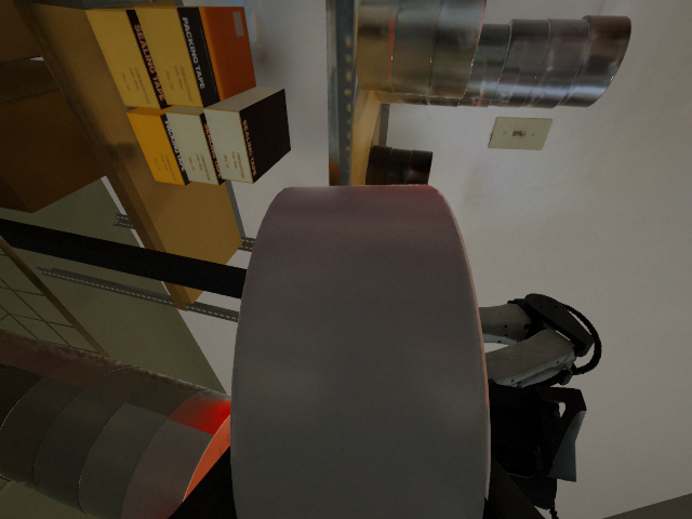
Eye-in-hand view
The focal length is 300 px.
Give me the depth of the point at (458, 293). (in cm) About 6.4 centimetres.
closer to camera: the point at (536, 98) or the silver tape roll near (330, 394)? The silver tape roll near (330, 394), I think.
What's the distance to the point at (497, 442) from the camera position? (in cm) Close to 25.6 centimetres.
